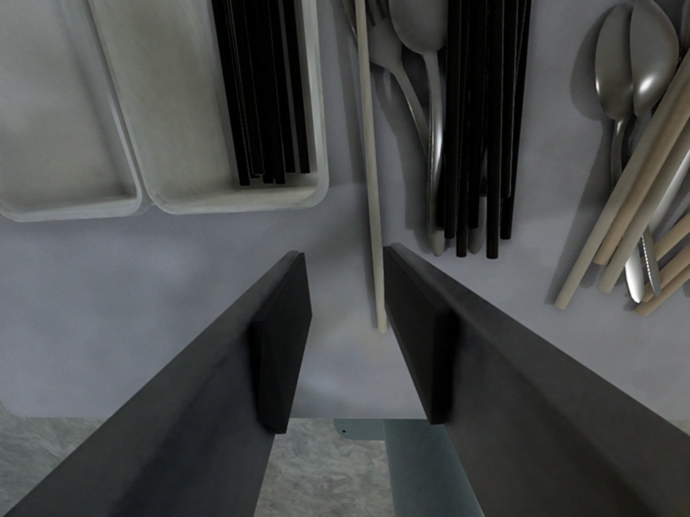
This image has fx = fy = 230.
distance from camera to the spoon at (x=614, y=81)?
Roughly 128 millimetres.
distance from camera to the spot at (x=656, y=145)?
Roughly 132 millimetres.
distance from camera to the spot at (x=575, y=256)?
Roughly 171 millimetres.
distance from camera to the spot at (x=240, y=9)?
Roughly 122 millimetres.
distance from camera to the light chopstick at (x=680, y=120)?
Roughly 125 millimetres.
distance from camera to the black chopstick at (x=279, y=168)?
Roughly 150 millimetres.
